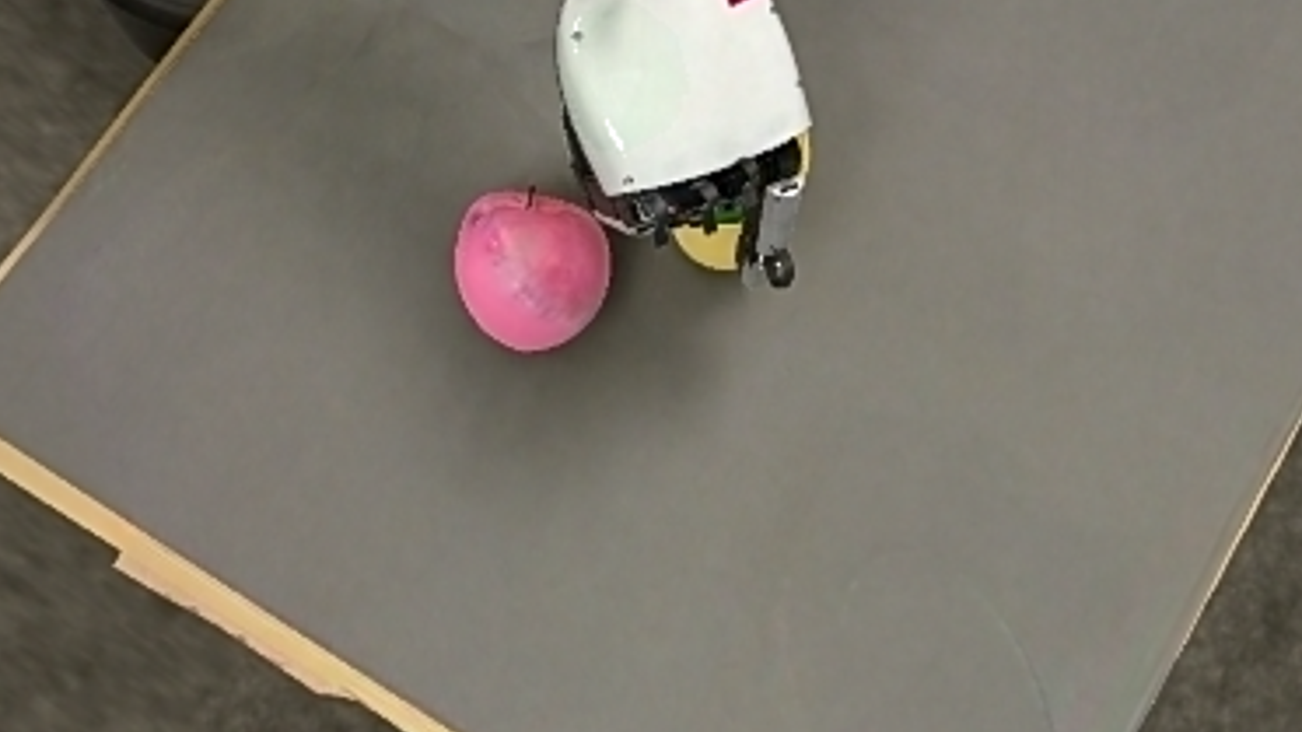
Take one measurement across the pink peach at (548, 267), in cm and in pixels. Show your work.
Physical size ≈ 7.3 cm
Opposite edges: (455, 267), (608, 267)
Size in pixels = 608 - 455 = 153 px
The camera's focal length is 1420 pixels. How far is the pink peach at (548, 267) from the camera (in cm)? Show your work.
Distance from the camera = focal length · physical size / size in pixels = 1420 · 7.3 / 153 = 67.8 cm
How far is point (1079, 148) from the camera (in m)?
0.766
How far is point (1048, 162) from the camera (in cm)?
76.4
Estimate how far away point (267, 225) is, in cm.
75.1
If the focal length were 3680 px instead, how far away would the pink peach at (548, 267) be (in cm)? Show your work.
Distance from the camera = focal length · physical size / size in pixels = 3680 · 7.3 / 153 = 175.6 cm
